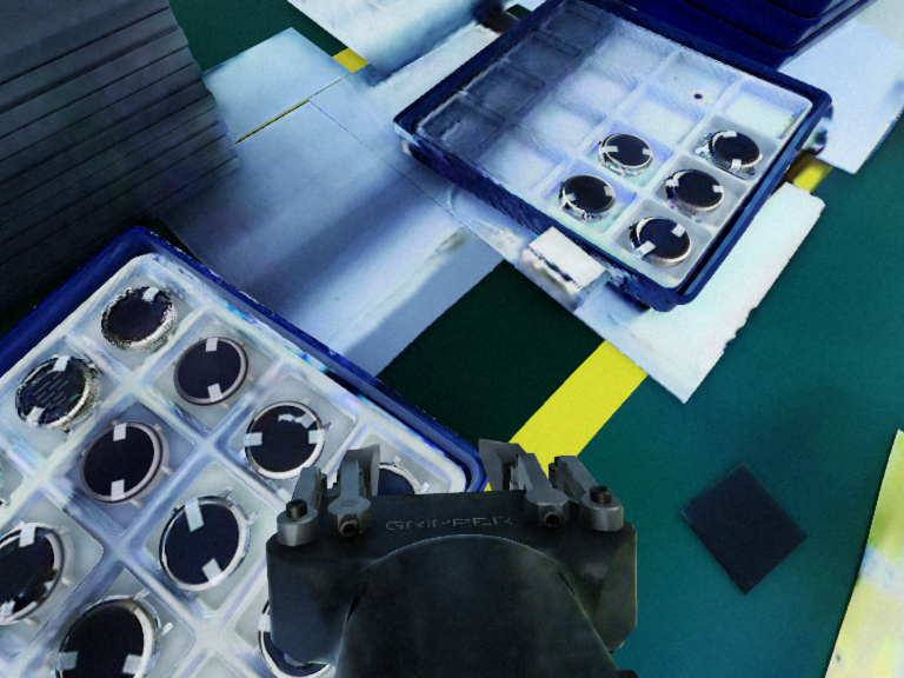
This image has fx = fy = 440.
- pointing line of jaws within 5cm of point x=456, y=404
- yes
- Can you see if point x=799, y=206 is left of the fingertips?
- no
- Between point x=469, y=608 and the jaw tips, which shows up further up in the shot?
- the jaw tips
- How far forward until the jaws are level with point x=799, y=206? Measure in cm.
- 16.0cm
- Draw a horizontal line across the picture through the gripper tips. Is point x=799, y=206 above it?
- yes
